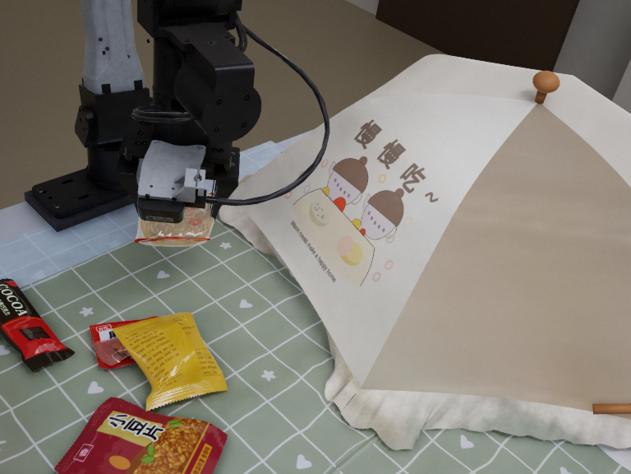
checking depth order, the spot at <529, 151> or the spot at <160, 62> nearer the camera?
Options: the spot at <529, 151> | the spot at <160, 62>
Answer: the spot at <160, 62>
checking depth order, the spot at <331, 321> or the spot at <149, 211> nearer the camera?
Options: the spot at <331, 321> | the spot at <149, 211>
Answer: the spot at <149, 211>
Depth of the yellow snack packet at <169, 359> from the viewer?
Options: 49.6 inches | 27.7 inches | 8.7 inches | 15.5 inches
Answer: 27.7 inches
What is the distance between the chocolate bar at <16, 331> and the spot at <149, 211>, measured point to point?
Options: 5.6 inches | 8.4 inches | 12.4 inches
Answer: 8.4 inches
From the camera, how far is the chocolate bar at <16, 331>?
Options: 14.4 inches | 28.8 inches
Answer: 28.8 inches
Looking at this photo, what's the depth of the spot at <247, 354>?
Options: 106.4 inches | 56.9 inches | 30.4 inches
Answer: 30.4 inches
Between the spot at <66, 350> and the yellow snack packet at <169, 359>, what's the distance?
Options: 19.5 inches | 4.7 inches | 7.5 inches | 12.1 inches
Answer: 4.7 inches
